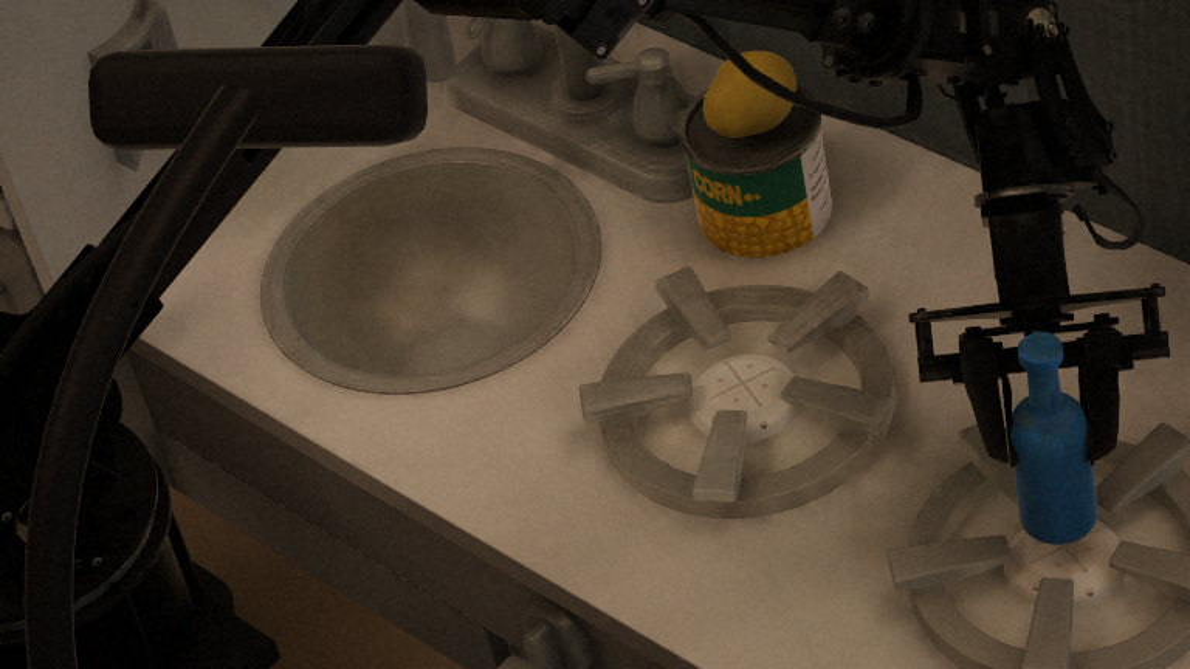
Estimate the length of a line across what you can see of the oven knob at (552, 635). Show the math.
Physical size ≈ 2.7 cm
Edge pixels: (523, 635), (585, 635)
Size in pixels = 585 − 523 = 62 px
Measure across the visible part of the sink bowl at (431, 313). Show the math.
Physical size ≈ 16.3 cm
Edge pixels: (262, 312), (599, 228)
Size in pixels = √((599 − 262)² + (312 − 228)²) = 347 px
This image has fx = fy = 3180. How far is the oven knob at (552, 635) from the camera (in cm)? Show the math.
Distance from the camera = focal length × physical size / size in pixels = 3180 × 2.7 / 62 = 138.5 cm
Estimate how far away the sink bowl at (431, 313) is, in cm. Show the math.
Distance from the camera = focal length × physical size / size in pixels = 3180 × 16.3 / 347 = 149.4 cm
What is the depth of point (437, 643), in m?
1.511
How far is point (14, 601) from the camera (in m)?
1.090
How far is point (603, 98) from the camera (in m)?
1.528
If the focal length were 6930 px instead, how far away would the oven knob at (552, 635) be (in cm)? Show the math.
Distance from the camera = focal length × physical size / size in pixels = 6930 × 2.7 / 62 = 301.8 cm
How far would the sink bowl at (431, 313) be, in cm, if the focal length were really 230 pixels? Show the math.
Distance from the camera = focal length × physical size / size in pixels = 230 × 16.3 / 347 = 10.8 cm
